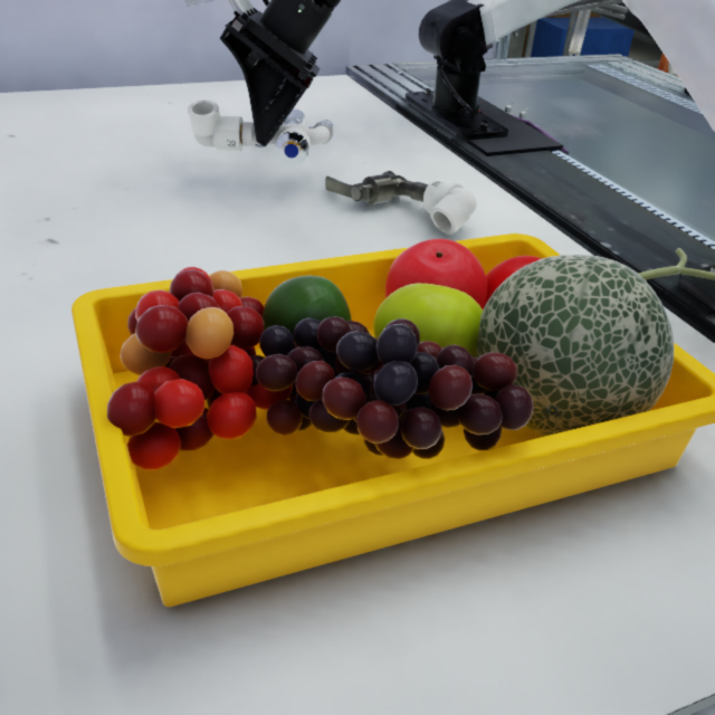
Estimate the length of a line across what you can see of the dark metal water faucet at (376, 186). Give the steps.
Real size ≈ 2.9 cm
Opposite edges: (376, 175), (377, 203)
Size in the image = √((377 - 376)² + (203 - 175)²) = 28 px
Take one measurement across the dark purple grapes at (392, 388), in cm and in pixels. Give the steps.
Real size ≈ 15.8 cm
Opposite edges: (251, 384), (528, 392)
Size in the image = √((528 - 251)² + (392 - 384)²) = 277 px
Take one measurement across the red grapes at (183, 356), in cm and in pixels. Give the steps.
Real size ≈ 9.4 cm
Opposite edges: (157, 290), (214, 435)
Size in the image = √((214 - 157)² + (435 - 290)²) = 156 px
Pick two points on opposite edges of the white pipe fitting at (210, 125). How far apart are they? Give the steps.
Real size ≈ 5.4 cm
Opposite edges: (189, 125), (240, 125)
Size in the image = 240 - 189 = 51 px
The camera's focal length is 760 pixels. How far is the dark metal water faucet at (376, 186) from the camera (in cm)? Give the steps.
Depth = focal length · real size / size in the image = 760 · 2.9 / 28 = 78.7 cm
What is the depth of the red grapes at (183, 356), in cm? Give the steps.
Depth = focal length · real size / size in the image = 760 · 9.4 / 156 = 45.8 cm
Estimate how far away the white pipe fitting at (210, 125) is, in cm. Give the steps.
Depth = focal length · real size / size in the image = 760 · 5.4 / 51 = 80.5 cm
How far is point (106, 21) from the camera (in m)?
1.142
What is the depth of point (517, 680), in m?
0.373
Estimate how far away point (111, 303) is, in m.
0.528
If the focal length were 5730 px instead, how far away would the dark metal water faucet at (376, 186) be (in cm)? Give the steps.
Depth = focal length · real size / size in the image = 5730 · 2.9 / 28 = 593.5 cm
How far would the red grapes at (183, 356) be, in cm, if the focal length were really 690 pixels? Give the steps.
Depth = focal length · real size / size in the image = 690 · 9.4 / 156 = 41.6 cm
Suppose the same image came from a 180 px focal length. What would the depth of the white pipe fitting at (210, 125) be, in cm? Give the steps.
Depth = focal length · real size / size in the image = 180 · 5.4 / 51 = 19.1 cm
